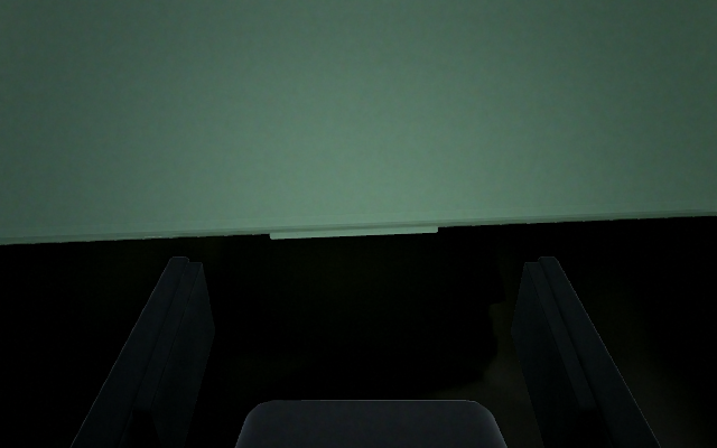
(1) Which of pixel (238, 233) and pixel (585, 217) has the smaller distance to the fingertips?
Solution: pixel (238, 233)
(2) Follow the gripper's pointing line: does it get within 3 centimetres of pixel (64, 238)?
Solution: no
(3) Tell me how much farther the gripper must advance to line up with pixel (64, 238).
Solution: 0.5 centimetres
